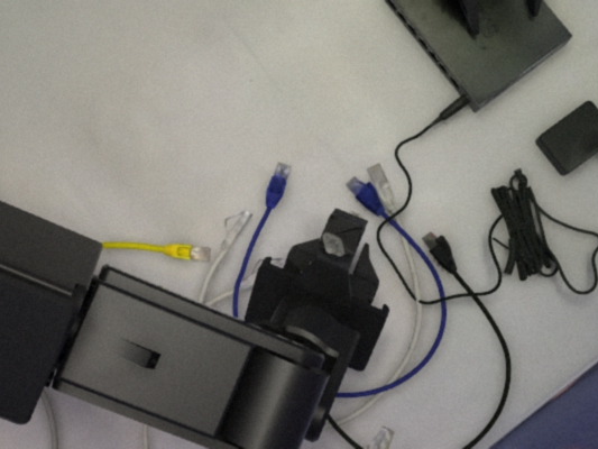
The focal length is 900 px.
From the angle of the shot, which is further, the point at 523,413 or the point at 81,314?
the point at 523,413

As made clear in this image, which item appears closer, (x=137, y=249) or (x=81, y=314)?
(x=81, y=314)

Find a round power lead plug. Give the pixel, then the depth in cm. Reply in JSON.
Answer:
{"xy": [441, 117], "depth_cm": 76.2}

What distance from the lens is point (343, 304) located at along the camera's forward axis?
662 millimetres

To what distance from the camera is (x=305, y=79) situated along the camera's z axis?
0.789 meters

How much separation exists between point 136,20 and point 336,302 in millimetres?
327

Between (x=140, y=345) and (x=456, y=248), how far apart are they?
336 millimetres

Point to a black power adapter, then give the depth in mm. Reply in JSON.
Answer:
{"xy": [578, 147], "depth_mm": 748}

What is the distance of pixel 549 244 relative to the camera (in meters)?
0.762

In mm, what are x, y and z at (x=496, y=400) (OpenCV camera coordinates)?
(164, 146, 752)

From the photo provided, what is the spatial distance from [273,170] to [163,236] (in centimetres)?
11.2

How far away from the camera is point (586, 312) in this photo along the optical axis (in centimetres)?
75.5

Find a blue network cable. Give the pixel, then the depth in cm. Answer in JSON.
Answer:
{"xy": [442, 303], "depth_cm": 75.6}

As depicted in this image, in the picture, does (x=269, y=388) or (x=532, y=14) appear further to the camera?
(x=532, y=14)

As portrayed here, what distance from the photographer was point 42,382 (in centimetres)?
48.3

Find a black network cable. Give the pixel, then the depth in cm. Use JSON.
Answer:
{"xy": [505, 346], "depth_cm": 74.9}

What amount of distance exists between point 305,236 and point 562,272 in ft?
0.699

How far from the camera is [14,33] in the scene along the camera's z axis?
2.659 feet

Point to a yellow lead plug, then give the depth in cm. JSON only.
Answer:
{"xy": [186, 253], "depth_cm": 76.5}

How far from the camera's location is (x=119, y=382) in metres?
0.518

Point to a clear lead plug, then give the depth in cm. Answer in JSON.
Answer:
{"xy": [238, 230], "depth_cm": 76.7}

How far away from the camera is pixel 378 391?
0.749 meters

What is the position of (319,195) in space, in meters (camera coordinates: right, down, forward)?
(0.017, -0.025, 0.778)
